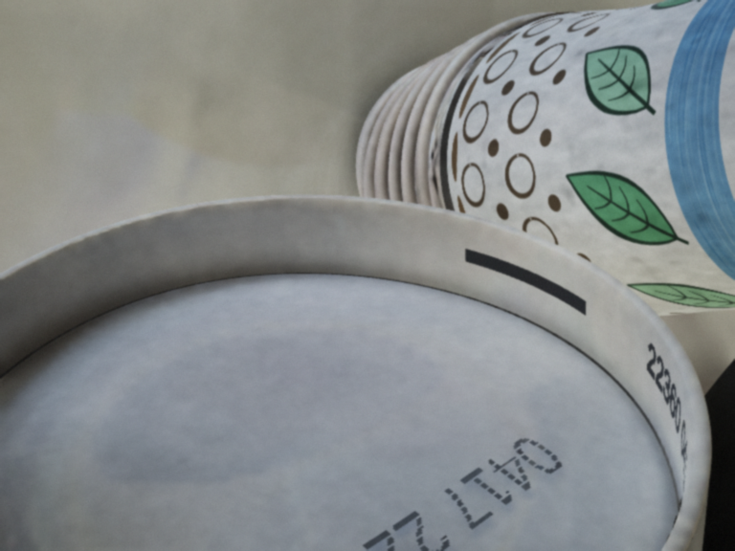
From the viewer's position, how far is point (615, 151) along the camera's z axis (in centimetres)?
16.6

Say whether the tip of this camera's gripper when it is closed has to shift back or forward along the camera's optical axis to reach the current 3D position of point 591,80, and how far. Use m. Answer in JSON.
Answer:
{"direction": "forward", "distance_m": 0.089}

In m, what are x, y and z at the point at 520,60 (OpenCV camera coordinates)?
(0.036, -0.050, 0.203)

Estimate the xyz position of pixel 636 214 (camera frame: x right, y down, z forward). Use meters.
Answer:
(0.051, -0.012, 0.166)

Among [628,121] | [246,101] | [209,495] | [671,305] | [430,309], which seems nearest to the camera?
[209,495]

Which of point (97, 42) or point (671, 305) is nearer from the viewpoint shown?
point (671, 305)

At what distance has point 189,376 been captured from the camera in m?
0.075

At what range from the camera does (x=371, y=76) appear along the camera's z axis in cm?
27.5

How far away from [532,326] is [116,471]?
40mm

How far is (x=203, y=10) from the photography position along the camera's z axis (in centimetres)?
25.6

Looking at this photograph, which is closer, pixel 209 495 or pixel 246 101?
pixel 209 495

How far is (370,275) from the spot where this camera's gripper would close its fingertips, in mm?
25

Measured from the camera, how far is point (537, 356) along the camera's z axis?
0.254ft

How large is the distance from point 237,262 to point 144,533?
0.038 m

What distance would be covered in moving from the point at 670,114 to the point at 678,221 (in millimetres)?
19

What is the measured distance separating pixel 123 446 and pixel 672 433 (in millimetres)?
41

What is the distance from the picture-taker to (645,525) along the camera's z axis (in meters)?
0.060

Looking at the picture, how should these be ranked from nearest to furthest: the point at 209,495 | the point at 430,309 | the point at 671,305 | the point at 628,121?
the point at 209,495 → the point at 430,309 → the point at 628,121 → the point at 671,305

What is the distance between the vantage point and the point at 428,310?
84 mm

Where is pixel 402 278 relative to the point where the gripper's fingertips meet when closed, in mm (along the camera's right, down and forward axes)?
(9, -24, 6)

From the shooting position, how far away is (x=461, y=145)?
209 millimetres

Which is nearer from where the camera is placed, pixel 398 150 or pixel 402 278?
pixel 402 278

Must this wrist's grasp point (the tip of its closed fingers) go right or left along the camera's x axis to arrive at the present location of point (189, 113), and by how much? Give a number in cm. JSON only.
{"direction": "left", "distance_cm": 4.7}

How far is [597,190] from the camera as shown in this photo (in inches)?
6.80

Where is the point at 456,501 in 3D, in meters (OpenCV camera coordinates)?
(0.006, 0.016, 0.062)
